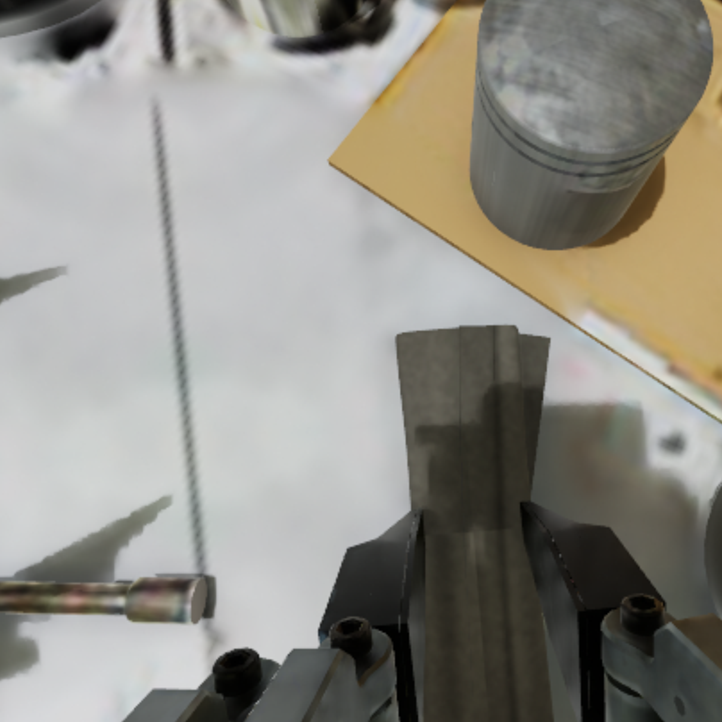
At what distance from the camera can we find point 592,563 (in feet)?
0.27

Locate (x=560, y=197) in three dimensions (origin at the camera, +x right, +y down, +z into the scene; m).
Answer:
(0.054, -0.041, 0.141)

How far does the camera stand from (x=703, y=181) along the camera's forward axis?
168 mm

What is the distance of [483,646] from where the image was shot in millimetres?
120

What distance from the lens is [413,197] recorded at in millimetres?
183

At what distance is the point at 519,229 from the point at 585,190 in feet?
0.10

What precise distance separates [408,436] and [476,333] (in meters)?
0.03

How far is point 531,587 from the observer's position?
0.400 ft

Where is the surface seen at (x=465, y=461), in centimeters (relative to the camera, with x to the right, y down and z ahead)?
(2.7, 2.5, 13.0)

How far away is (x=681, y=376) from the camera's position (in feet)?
0.51

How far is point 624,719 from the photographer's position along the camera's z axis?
60mm

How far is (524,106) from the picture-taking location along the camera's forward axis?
4.89 inches

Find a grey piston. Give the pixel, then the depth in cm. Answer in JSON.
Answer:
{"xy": [640, 34], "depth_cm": 12.0}
